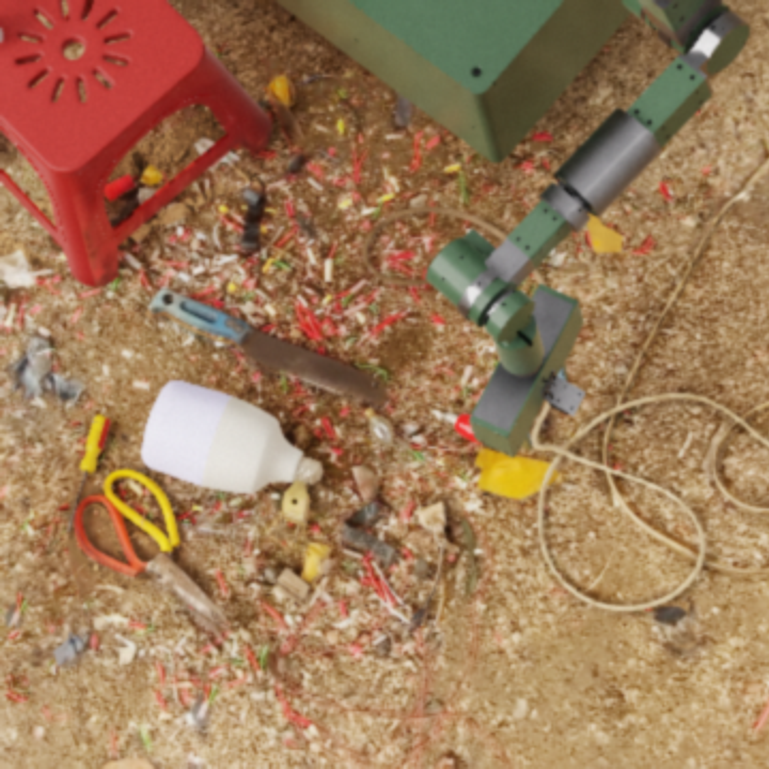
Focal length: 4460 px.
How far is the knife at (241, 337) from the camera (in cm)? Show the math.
Physical span ≈ 26.4 cm
Edge pixels: (151, 299), (386, 400)
Apparent span = √((386 - 151)² + (400 - 299)²) = 256 px
Depth = focal length · physical span / apparent span = 4460 · 26.4 / 256 = 459.9 cm
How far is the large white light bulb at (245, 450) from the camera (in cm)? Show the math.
Physical span ≈ 18.2 cm
Edge pixels: (149, 418), (322, 476)
Apparent span = √((322 - 149)² + (476 - 418)²) = 182 px
Depth = focal length · physical span / apparent span = 4460 · 18.2 / 182 = 446.0 cm
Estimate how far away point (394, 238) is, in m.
4.596
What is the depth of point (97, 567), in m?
4.502
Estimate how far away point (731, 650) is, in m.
4.445
